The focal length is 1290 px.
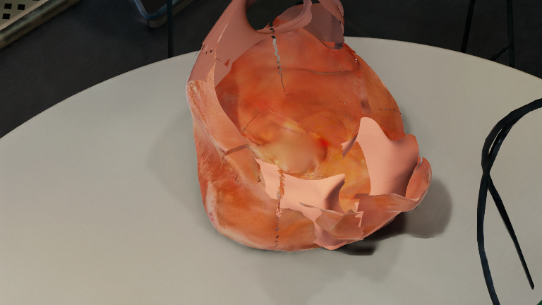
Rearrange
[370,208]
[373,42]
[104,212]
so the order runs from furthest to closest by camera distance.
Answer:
[373,42] → [104,212] → [370,208]

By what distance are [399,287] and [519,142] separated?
203mm

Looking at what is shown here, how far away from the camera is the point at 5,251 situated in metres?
1.238

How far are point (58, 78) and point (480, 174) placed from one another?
1710mm

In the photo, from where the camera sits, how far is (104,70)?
2.811 metres

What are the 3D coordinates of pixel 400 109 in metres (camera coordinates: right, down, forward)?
(0.131, -0.043, 1.300)

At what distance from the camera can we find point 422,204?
4.031ft

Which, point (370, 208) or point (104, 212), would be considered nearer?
point (370, 208)

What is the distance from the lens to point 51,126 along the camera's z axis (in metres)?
1.328

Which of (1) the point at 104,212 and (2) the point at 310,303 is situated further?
(1) the point at 104,212

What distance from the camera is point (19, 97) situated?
9.120ft

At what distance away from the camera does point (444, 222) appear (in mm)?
1214

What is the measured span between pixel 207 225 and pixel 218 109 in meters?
0.117

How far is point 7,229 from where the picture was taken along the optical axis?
4.114ft

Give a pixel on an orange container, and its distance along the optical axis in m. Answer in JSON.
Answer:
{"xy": [282, 164], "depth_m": 1.270}

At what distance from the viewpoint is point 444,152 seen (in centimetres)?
126.4

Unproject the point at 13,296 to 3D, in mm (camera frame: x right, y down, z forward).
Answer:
(-242, 135, 1207)

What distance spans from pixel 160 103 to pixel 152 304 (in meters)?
0.240
